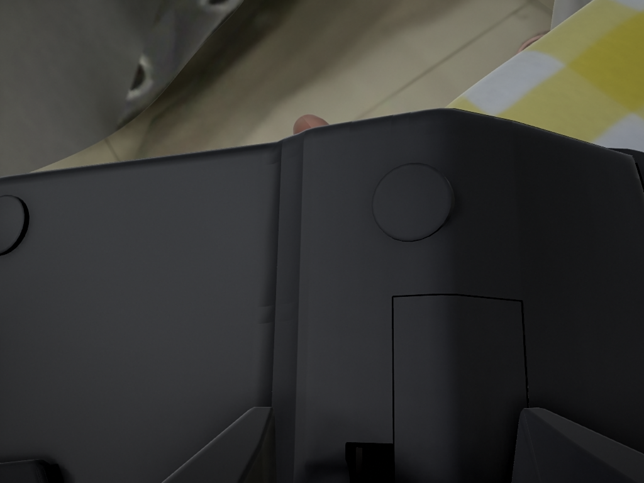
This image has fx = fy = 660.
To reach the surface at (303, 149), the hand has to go left.
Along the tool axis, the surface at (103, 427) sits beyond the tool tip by 2.2cm.
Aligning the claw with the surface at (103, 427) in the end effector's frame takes 4.6cm left and 1.3cm down.
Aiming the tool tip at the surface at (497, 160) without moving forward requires 1.7cm right and 3.2cm up.
